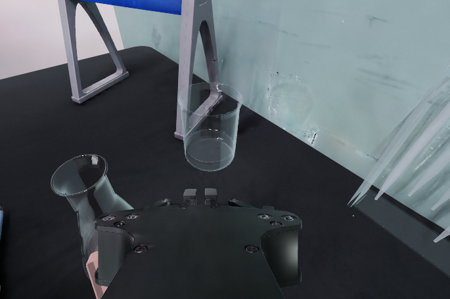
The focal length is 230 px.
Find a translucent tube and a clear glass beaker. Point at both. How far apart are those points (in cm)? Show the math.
Translucent tube: pixel (447, 155), depth ≈ 22.9 cm
Clear glass beaker: pixel (204, 148), depth ≈ 34.5 cm
Gap across the image ≈ 23.9 cm
Depth gap = 34.5 - 22.9 = 11.6 cm
Total distance = √(gap across the image² + depth gap²) = √(23.9² + 11.6²) = 26.6 cm
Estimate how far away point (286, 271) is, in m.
0.094
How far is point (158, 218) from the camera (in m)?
0.103
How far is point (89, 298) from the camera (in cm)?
25.2
